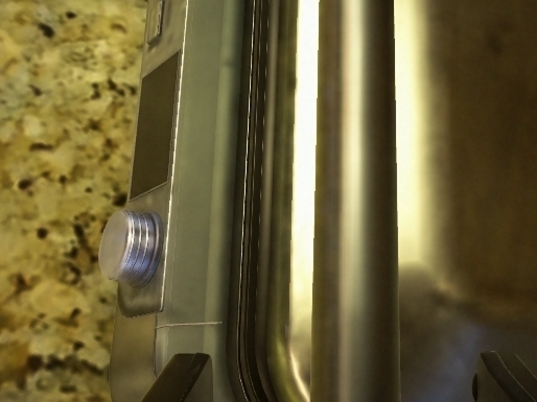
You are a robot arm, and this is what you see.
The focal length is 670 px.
- wrist-cam fingertip alignment to the spot at (x=279, y=253) (millimeters; positive means right and up): (-21, 9)
- pre-approach end effector alignment for the spot at (x=468, y=135) (millimeters; positive means right and up): (47, 49)
- the spot at (x=305, y=392) left/right of gripper: left
